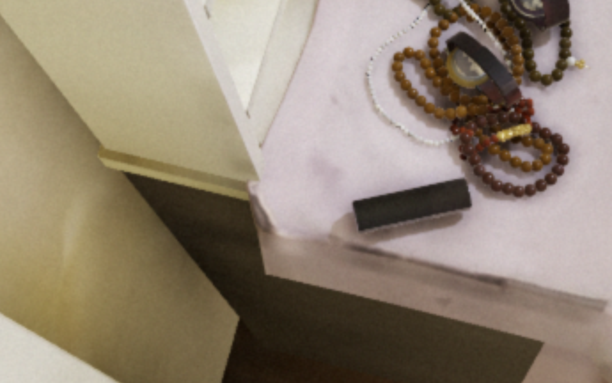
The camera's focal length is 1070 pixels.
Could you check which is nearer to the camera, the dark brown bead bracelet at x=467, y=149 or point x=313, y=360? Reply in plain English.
Looking at the dark brown bead bracelet at x=467, y=149 and point x=313, y=360, what sits nearer the lens is the dark brown bead bracelet at x=467, y=149.
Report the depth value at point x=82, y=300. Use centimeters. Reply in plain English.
The z-distance from the camera to point x=82, y=300 is 83.9 cm.
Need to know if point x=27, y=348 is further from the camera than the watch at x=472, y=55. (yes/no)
no
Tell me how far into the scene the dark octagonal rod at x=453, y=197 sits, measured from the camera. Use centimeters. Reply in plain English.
From where the picture was taken, the dark octagonal rod at x=453, y=197 is about 67.0 cm away.
